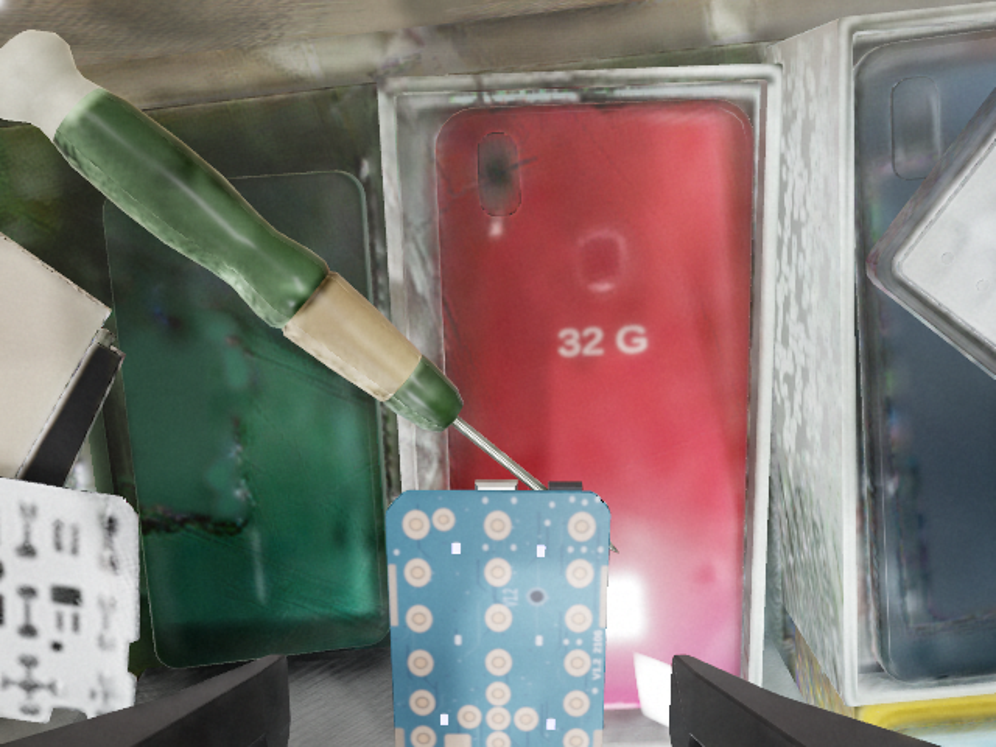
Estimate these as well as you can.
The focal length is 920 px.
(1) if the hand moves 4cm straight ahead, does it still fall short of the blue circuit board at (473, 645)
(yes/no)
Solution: no
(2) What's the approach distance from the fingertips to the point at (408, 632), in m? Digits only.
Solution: 0.018
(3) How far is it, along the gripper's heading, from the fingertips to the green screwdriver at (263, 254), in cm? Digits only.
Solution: 1.0
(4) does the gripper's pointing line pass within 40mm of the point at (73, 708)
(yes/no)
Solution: no
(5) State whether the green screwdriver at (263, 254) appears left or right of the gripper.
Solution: left
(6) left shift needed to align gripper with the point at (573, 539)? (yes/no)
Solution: no
